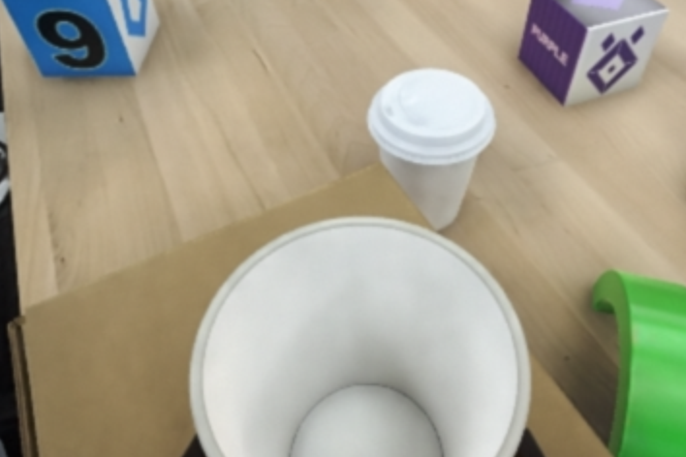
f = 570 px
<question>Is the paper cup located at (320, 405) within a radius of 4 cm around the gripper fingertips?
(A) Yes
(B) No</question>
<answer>(B)</answer>
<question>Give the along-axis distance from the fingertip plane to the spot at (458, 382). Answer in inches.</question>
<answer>0.5 in.</answer>
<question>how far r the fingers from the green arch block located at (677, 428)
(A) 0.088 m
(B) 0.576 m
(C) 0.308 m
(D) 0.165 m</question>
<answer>(D)</answer>
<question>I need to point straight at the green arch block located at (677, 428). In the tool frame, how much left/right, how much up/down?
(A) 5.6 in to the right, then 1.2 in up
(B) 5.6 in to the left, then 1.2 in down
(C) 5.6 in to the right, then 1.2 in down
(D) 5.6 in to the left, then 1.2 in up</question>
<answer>(C)</answer>
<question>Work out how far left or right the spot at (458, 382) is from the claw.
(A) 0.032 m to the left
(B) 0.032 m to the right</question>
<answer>(B)</answer>
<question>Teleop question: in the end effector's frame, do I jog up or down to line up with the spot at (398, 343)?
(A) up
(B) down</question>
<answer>(A)</answer>
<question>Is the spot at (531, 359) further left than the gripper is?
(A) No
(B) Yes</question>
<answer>(A)</answer>
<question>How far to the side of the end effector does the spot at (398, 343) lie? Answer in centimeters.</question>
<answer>1.2 cm to the right.</answer>
